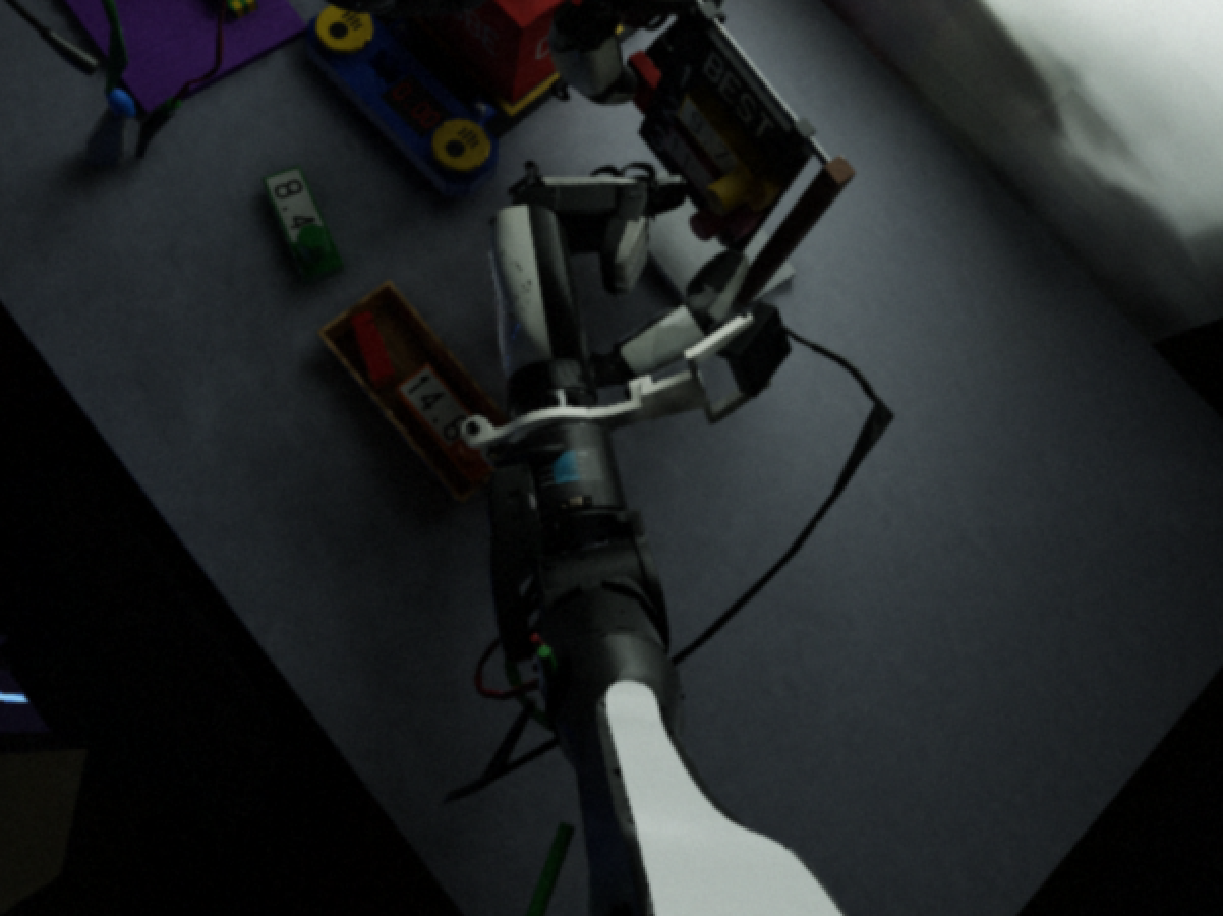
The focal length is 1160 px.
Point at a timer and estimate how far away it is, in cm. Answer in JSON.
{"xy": [408, 115], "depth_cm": 77.9}
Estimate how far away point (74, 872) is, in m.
1.059
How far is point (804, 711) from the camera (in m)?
0.708
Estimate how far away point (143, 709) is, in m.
1.114
